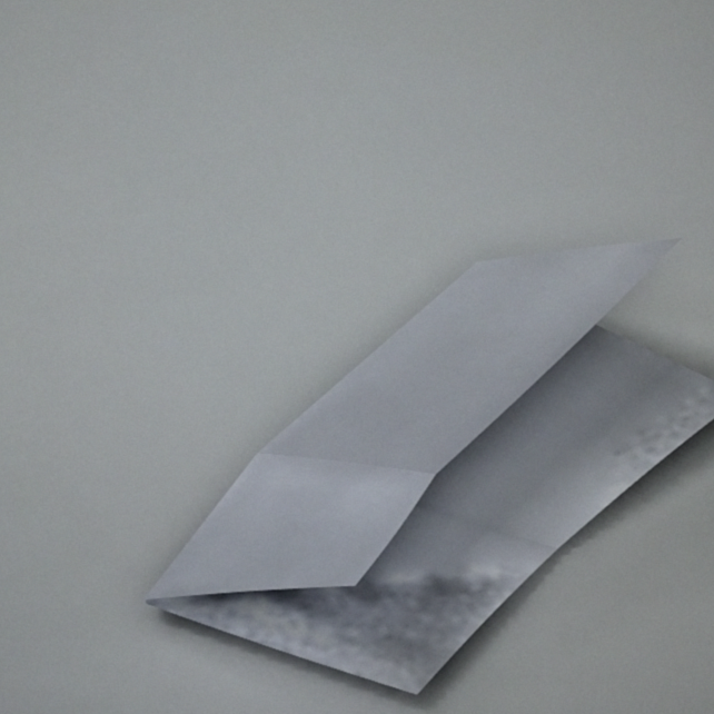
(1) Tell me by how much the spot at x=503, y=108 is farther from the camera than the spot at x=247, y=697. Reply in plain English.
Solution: The depth gap between the spot at x=247, y=697 and the farther spot at x=503, y=108 is 4.9 inches.
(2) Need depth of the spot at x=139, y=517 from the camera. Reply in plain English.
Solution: The spot at x=139, y=517 has a depth from the camera of 24.2 inches.
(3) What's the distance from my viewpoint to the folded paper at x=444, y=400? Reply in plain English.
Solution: From the lens, the folded paper at x=444, y=400 is about 23.9 inches away.
